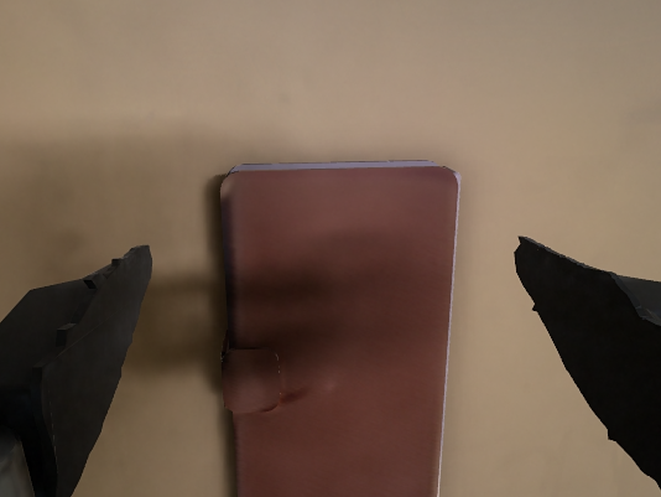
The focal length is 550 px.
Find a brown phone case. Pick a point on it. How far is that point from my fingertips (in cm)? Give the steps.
Where the fingertips would meet: at (331, 241), depth ≈ 13.2 cm
Brown phone case: at (310, 474), depth ≈ 22.1 cm
Forward = object depth - fingertip depth = 22.1 - 13.2 = 8.9 cm
Right of the fingertips ≈ -0.3 cm
Down from the fingertips ≈ 9.3 cm
Distance = sqrt(forward^2 + right^2 + down^2) = sqrt(8.9^2 + (-0.3)^2 + 9.3^2) = 12.9 cm
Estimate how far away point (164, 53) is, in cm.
19.3
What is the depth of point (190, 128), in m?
0.200
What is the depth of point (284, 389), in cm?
21.0
